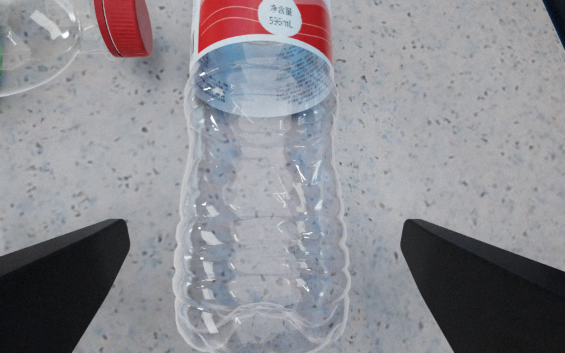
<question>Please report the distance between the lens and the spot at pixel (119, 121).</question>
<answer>~14.3 cm</answer>
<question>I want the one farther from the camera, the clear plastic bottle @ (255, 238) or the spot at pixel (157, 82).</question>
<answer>The spot at pixel (157, 82)</answer>
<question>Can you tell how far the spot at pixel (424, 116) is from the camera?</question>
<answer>~17.9 cm</answer>
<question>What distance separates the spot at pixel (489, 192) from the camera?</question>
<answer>~17.9 cm</answer>
